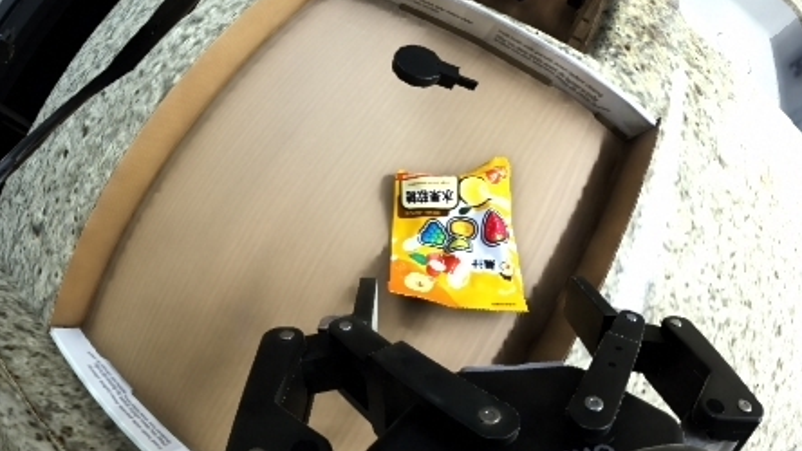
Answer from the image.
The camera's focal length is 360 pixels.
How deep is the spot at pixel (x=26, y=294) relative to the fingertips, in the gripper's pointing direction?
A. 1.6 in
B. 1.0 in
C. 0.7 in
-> A
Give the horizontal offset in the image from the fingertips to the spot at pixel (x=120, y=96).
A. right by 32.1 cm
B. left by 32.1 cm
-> B
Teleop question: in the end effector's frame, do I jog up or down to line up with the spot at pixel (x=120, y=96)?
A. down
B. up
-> B
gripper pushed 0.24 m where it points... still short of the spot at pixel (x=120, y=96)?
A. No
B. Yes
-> A
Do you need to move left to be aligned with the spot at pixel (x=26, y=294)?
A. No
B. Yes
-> B
